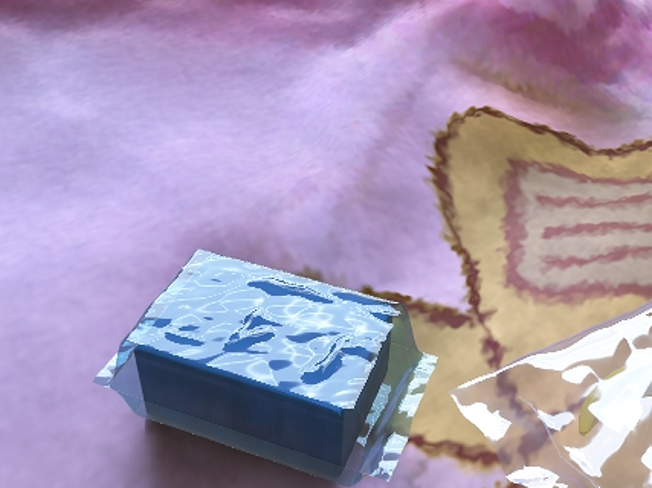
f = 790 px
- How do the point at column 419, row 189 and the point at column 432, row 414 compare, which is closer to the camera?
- The point at column 432, row 414.
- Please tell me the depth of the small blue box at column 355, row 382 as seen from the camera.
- 13.5 centimetres.
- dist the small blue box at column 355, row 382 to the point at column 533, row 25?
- 17.0 centimetres.
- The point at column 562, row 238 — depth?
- 19.8 centimetres.
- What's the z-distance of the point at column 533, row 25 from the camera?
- 26.1 centimetres.
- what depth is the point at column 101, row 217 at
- 20.2 centimetres.
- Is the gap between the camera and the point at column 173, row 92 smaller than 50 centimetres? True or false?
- True.
